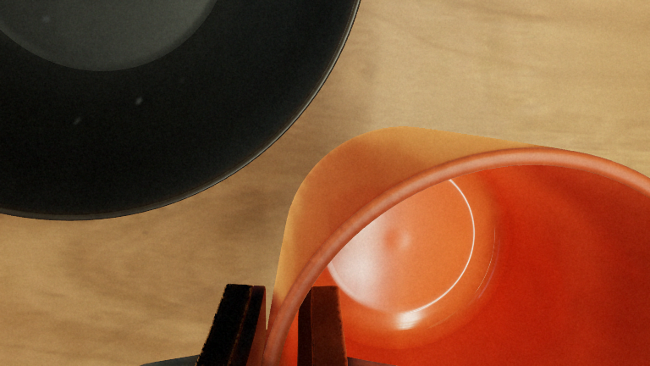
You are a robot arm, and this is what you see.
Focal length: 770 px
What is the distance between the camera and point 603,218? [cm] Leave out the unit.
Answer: 14.1
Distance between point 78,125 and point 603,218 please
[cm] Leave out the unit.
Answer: 18.6
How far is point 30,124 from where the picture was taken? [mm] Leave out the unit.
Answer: 260
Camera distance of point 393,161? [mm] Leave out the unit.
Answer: 126
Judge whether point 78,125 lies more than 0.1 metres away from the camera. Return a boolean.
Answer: true
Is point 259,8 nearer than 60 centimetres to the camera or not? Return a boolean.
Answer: true
